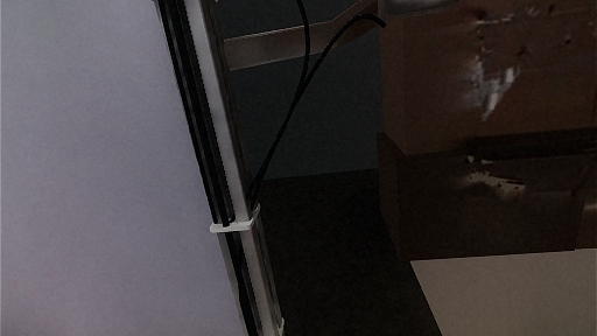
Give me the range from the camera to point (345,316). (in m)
1.25 metres
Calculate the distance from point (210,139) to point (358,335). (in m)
1.22 metres
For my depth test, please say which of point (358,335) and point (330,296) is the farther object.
Point (330,296)
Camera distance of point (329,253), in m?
1.69 metres
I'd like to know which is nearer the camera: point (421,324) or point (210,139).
Point (210,139)
